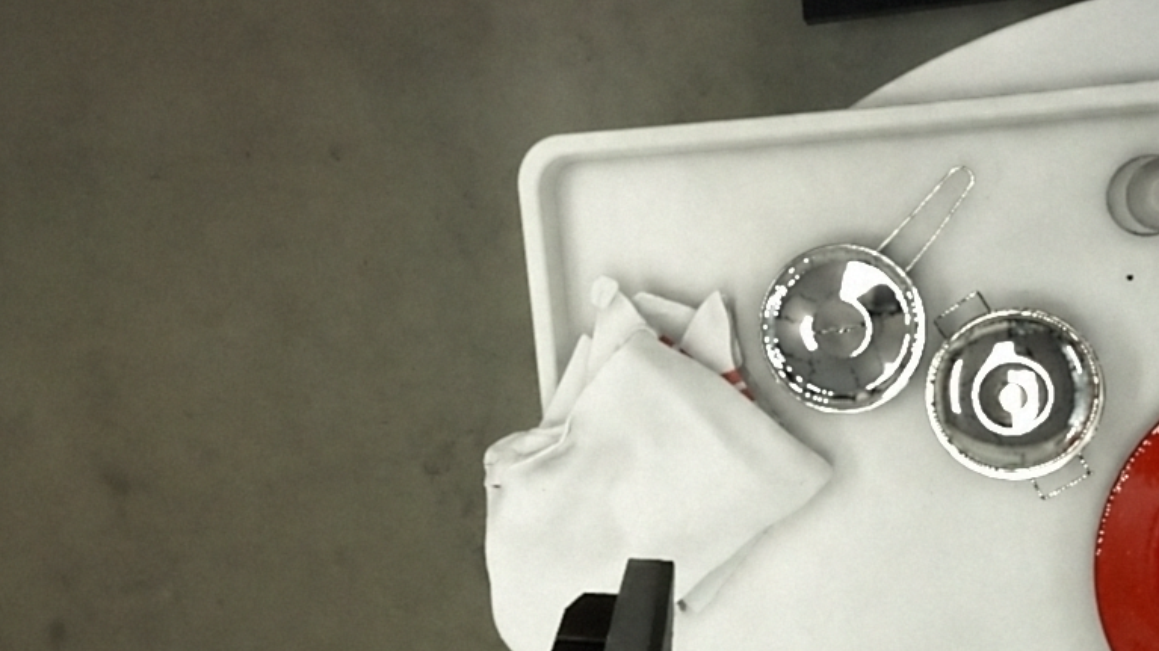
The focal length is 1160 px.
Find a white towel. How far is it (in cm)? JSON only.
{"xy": [689, 484], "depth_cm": 68.1}
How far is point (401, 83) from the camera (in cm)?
151.4
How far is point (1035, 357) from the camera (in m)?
0.648
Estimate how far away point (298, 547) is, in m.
1.663
